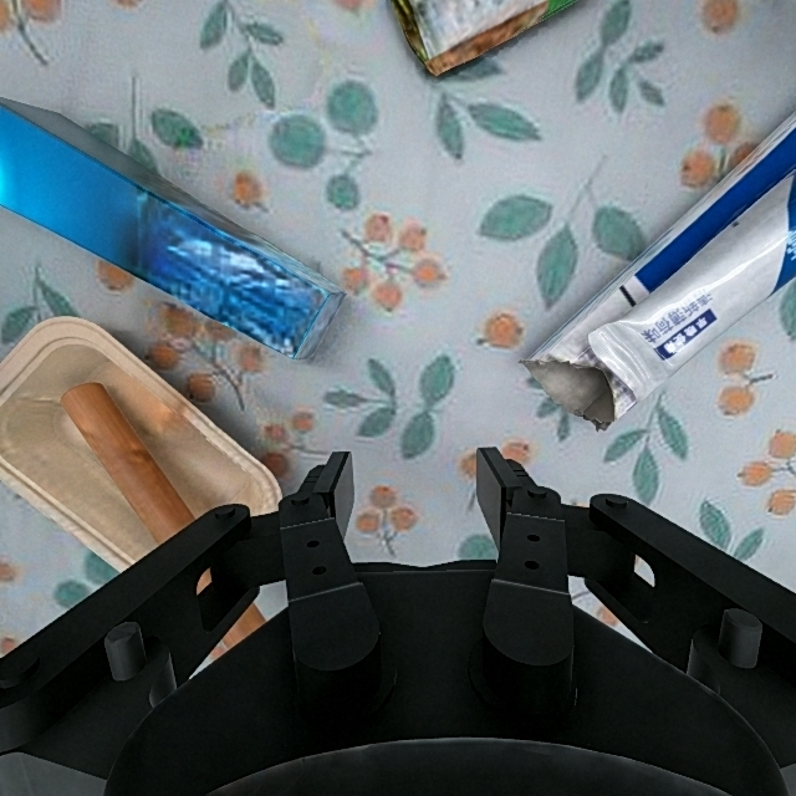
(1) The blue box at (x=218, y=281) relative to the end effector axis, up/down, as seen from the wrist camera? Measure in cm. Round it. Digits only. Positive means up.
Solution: 8
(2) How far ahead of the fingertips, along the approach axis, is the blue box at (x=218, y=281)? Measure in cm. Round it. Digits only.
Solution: 9
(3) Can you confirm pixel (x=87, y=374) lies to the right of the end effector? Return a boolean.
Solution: False
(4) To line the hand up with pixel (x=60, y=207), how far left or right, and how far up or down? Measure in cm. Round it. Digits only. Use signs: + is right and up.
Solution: (-19, 11)
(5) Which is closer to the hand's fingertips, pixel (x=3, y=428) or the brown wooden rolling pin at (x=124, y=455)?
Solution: brown wooden rolling pin at (x=124, y=455)
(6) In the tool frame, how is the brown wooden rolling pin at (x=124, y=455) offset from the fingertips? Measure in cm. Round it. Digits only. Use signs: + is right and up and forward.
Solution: (-18, -3, 10)
